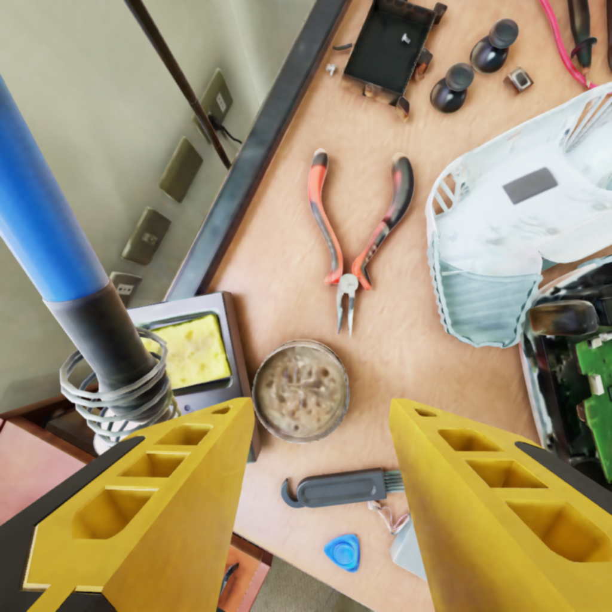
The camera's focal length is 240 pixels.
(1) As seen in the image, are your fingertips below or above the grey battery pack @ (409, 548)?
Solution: above
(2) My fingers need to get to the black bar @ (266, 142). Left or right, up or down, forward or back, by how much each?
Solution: left by 3.7 cm, up by 10.9 cm, forward by 13.0 cm
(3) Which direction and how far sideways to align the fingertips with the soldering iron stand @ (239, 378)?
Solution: left by 5.1 cm
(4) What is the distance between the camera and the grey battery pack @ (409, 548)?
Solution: 15.7 cm
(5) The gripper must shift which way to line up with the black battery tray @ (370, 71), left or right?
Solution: right
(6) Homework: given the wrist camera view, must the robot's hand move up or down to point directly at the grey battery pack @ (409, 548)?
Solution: down
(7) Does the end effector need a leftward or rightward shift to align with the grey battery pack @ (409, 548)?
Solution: right
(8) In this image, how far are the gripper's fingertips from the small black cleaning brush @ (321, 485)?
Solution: 11.3 cm
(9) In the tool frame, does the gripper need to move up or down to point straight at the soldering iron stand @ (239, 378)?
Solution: down
